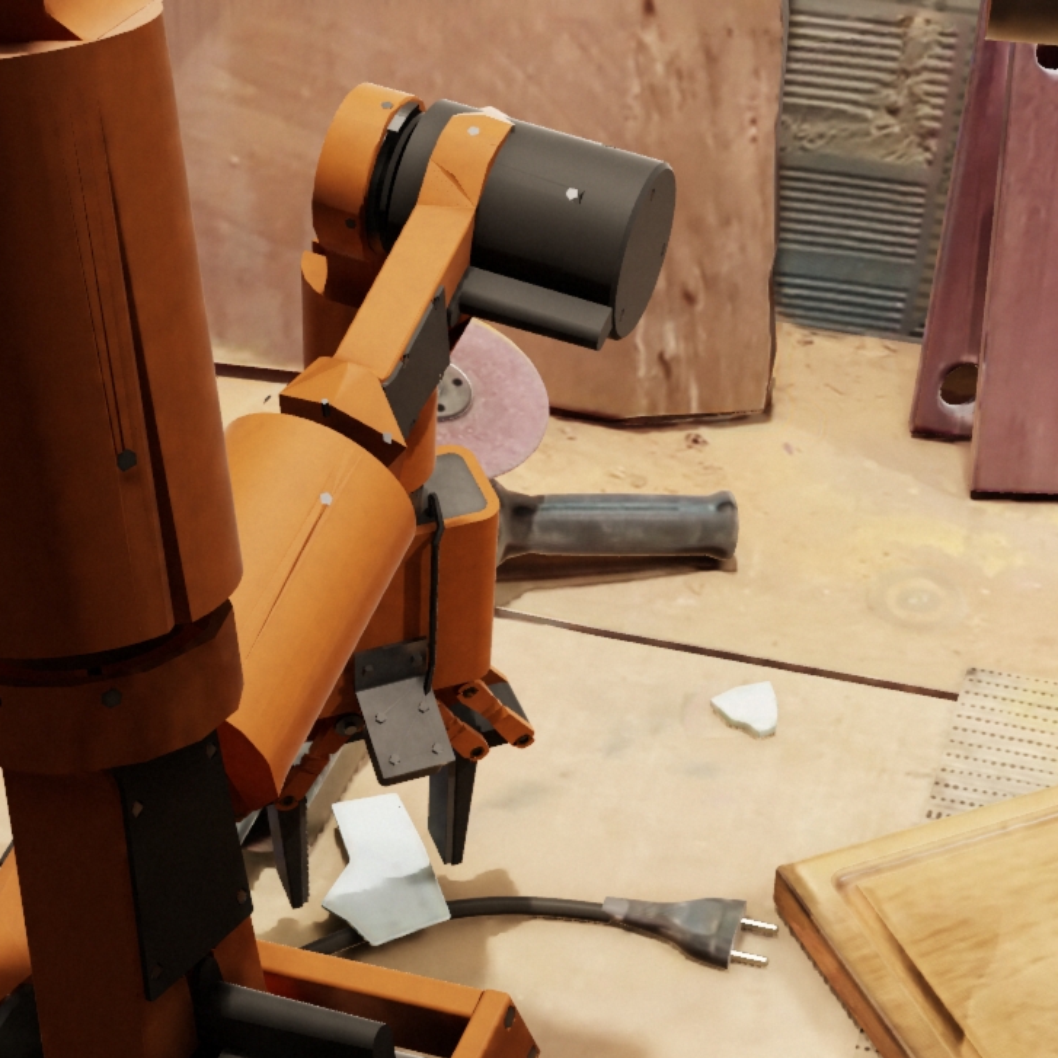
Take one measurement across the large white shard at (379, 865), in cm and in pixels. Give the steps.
Actual span ≈ 4.0 cm
Endpoints: (334, 882), (424, 849)
Span in the image = sqrt((424 - 334)^2 + (882 - 849)^2) = 96 px
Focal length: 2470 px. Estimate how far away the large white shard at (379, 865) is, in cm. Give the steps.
Distance = focal length * actual span / span in the image = 2470 * 4.0 / 96 = 102.9 cm
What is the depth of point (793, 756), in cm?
108.5
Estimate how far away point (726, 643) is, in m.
1.144
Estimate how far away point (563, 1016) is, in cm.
96.5
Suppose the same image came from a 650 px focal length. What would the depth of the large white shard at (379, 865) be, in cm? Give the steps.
Distance = focal length * actual span / span in the image = 650 * 4.0 / 96 = 27.1 cm
